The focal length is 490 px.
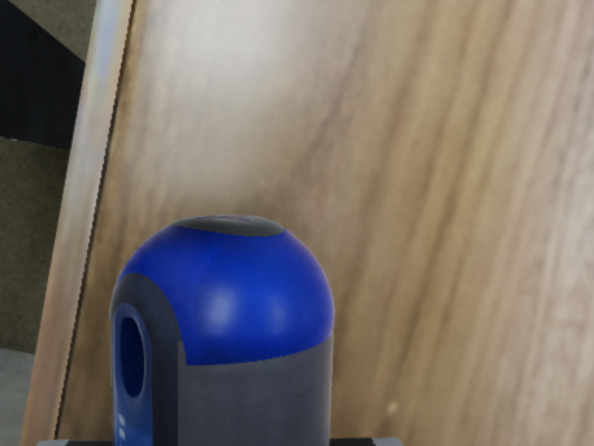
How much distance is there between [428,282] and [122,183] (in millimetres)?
72

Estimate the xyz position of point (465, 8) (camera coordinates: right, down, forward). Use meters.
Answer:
(0.036, -0.046, 0.110)

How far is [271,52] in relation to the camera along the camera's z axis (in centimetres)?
10.5

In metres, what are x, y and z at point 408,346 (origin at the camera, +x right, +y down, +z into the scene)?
(0.025, 0.028, 0.114)

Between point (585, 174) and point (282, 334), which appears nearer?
point (282, 334)

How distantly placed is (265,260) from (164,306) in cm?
1.4

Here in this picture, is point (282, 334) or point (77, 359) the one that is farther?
point (77, 359)

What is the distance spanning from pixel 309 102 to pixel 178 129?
0.029 m

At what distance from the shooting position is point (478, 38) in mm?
111

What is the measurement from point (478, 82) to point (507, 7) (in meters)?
0.017

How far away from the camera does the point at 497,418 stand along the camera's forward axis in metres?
0.119

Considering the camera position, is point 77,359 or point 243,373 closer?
point 243,373

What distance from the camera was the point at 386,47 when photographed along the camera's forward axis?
0.108 m

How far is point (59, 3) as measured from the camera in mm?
896

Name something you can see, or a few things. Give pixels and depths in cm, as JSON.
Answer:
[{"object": "screwdriver", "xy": [189, 403], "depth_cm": 5.8}]

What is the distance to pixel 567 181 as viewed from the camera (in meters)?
0.116

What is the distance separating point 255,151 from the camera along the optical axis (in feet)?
0.349

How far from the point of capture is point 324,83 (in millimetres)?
107
